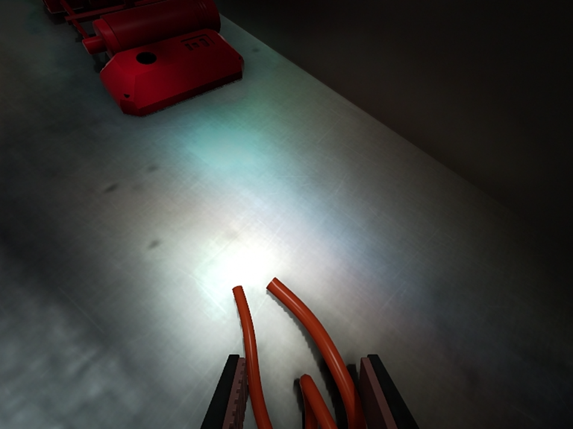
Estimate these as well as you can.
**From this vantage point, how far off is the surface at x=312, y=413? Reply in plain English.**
The surface at x=312, y=413 lies at roughly 10.9 centimeters from the camera.

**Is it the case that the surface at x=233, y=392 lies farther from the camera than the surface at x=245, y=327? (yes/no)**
No

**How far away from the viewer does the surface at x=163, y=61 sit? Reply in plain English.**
Looking through the camera, the surface at x=163, y=61 is about 16.7 centimeters away.

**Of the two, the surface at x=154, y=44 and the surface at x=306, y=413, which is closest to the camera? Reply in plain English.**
Of the two, the surface at x=154, y=44 and the surface at x=306, y=413, the one nearest the camera is the surface at x=306, y=413.

